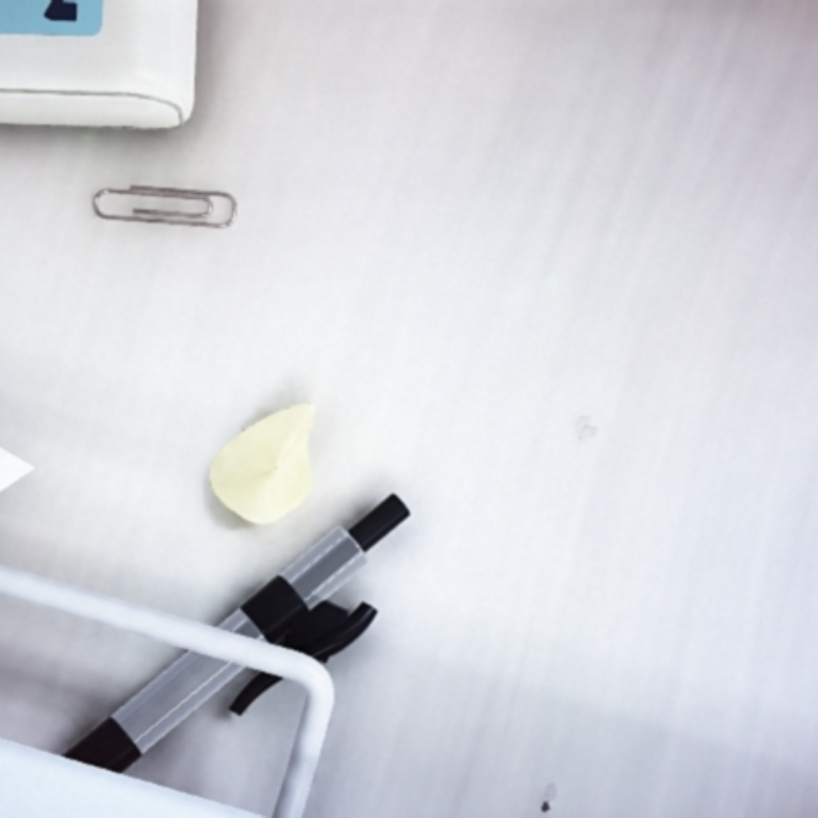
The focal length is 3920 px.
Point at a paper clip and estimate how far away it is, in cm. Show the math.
Pixel: (193, 191)
Edges: (93, 200), (236, 211)
Size in the image = sqrt((236 - 93)^2 + (211 - 200)^2) = 143 px
True size: about 3.0 cm
Distance = focal length * true size / size in the image = 3920 * 3.0 / 143 = 82.2 cm
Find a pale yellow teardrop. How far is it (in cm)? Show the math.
Pixel: (263, 489)
Edges: (249, 426), (300, 502)
Size in the image = sqrt((300 - 249)^2 + (502 - 426)^2) = 92 px
True size: about 1.9 cm
Distance = focal length * true size / size in the image = 3920 * 1.9 / 92 = 81.0 cm
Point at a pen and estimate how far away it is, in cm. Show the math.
Pixel: (285, 614)
Edges: (302, 555), (363, 632)
Size in the image = sqrt((363 - 302)^2 + (632 - 555)^2) = 98 px
True size: about 2.0 cm
Distance = focal length * true size / size in the image = 3920 * 2.0 / 98 = 80.0 cm
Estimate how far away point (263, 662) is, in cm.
76.1
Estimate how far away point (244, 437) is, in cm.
81.8
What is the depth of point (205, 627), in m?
0.763
